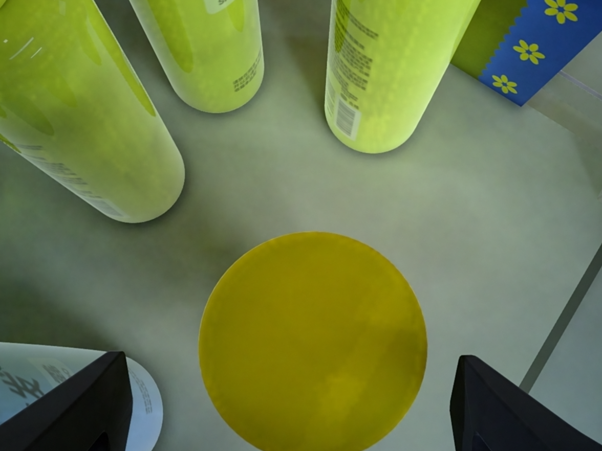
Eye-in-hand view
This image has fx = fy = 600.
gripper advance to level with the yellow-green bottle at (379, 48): 12.5 cm
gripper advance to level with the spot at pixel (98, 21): 9.6 cm
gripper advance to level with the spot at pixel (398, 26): 11.2 cm
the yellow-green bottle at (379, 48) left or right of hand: right
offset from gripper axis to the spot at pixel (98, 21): 5.5 cm left, 4.8 cm up
